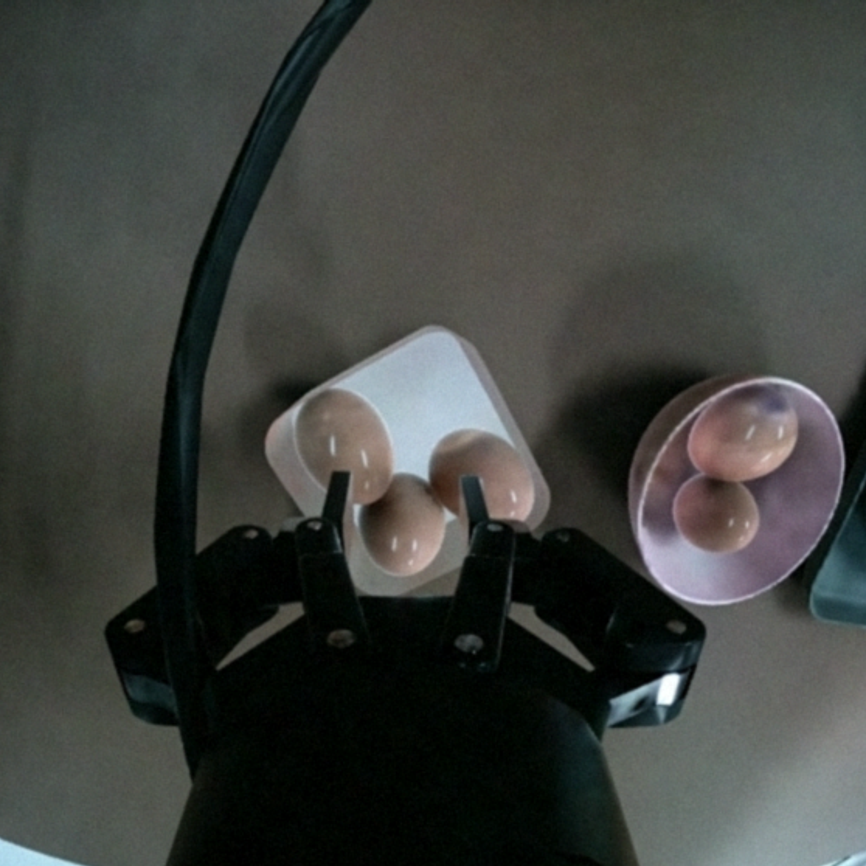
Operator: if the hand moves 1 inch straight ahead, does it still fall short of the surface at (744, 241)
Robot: yes
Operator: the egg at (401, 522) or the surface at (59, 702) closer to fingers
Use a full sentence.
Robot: Between the egg at (401, 522) and the surface at (59, 702), the closer to the fingers is the egg at (401, 522).
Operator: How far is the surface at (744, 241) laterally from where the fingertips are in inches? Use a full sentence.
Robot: The sideways correction needed to align the end effector with the surface at (744, 241) is 6.6 inches to the right.
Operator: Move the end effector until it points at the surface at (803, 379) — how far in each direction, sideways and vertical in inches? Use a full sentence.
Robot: Centering the claw on the surface at (803, 379) means moving it 8.5 inches to the right and 1.2 inches up.
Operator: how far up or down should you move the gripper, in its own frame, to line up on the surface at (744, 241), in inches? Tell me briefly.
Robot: The gripper should go 3.9 inches up.
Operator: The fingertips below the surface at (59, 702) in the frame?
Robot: No.
